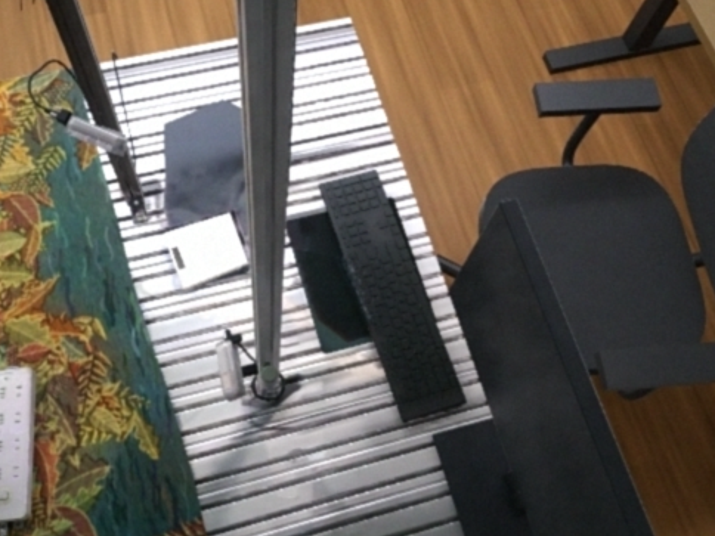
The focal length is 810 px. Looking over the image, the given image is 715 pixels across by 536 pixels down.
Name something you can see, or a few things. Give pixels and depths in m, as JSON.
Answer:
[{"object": "keyboard", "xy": [414, 359], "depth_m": 1.376}, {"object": "flat square block", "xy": [204, 247], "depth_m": 1.416}, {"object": "screen", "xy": [516, 477], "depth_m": 1.211}]

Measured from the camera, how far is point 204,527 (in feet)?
4.131

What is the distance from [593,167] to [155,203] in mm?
1015

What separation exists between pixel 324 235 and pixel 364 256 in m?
0.085

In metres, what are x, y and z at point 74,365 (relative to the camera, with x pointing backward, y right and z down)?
(-1.331, -0.468, 0.161)

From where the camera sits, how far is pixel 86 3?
98.57 inches

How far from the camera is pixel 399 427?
136.1cm

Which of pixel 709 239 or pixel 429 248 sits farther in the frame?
pixel 709 239

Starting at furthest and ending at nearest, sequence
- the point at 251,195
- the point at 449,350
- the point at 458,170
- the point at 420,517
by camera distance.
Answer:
the point at 458,170
the point at 449,350
the point at 420,517
the point at 251,195

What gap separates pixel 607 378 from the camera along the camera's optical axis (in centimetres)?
147.4

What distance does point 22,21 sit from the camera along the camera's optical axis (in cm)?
245.6

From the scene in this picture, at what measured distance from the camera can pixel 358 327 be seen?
140.2 cm

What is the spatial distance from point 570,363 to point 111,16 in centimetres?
205.5

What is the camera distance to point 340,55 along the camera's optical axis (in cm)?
161.6

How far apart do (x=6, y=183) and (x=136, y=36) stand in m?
1.184

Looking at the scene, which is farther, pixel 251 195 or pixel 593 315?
pixel 593 315

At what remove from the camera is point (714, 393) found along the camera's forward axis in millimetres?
2226

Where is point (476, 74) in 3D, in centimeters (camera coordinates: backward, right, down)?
(-254.4, 37.3, -60.8)
